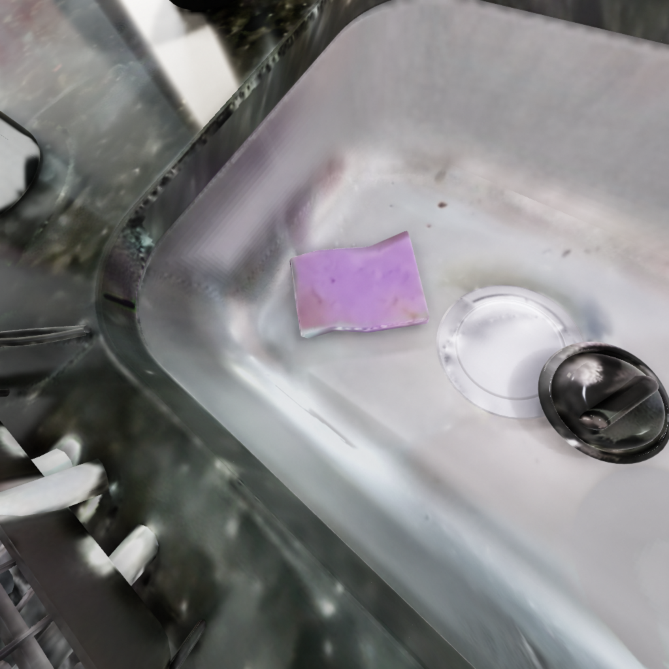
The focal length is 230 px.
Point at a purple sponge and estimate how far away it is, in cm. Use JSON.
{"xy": [382, 298], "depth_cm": 19.4}
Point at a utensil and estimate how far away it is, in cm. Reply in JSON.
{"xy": [32, 496], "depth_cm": 6.8}
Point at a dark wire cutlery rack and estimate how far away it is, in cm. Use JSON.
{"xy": [55, 557], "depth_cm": 6.2}
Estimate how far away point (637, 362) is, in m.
0.159
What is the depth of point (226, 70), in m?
0.132
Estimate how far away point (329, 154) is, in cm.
20.3
